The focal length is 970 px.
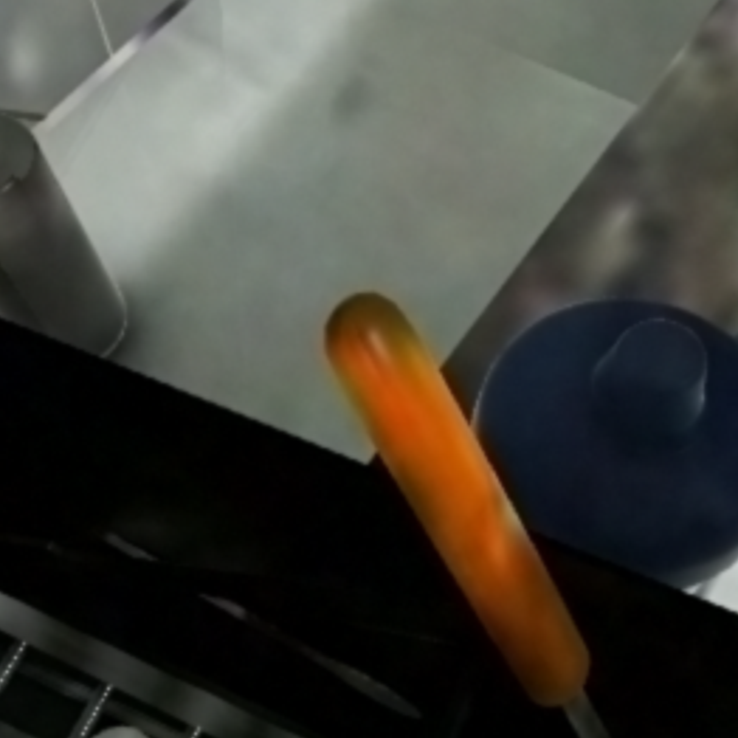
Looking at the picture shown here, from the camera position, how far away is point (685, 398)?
8.47 inches

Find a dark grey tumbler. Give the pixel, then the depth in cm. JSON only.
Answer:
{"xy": [35, 246], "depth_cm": 33.3}

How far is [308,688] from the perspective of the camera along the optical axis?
271 millimetres

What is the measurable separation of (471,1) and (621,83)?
0.093 m

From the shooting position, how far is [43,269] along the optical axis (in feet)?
1.127

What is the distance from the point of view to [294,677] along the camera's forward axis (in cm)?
27.2

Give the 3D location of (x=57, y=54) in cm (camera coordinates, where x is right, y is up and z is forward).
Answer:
(-14.7, 14.6, 46.4)

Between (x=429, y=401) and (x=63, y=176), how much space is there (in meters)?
0.355

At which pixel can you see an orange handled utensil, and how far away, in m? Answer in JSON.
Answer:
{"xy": [466, 528], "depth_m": 0.164}

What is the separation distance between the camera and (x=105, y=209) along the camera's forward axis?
45.0 centimetres

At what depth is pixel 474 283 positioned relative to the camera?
421 mm

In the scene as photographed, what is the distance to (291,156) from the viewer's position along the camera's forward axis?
1.519 feet

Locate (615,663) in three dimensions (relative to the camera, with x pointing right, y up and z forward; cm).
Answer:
(5.4, -6.5, 20.9)

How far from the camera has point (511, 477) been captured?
0.234m
